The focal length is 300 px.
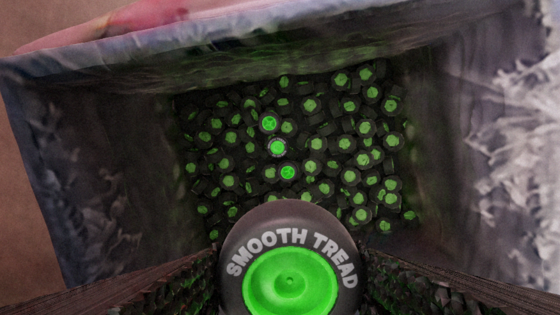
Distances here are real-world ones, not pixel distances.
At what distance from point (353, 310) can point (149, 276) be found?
67mm

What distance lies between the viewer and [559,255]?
394 mm

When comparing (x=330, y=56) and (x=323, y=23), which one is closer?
(x=323, y=23)

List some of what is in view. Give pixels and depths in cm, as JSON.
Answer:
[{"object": "wheels", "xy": [363, 129], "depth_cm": 71.7}, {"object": "black tire", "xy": [247, 245], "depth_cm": 9.2}, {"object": "green hub", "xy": [295, 299], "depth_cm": 9.9}]

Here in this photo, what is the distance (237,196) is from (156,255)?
29.0 cm

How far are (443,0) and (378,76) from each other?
0.35m

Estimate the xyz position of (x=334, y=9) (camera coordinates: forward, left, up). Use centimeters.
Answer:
(34.8, -6.2, 17.0)

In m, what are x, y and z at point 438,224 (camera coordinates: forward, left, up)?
(0.634, -0.337, -0.143)

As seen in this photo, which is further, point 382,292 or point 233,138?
point 233,138

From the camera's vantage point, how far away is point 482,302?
0.147 feet

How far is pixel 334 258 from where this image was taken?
0.304 feet

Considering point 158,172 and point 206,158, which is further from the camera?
point 206,158

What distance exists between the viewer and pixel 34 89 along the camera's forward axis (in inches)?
15.13

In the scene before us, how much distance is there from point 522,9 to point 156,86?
534 millimetres

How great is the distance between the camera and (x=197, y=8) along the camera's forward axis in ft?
1.22

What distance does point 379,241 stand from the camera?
707mm

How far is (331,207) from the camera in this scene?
78.0 centimetres

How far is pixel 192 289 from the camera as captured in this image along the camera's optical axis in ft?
0.24
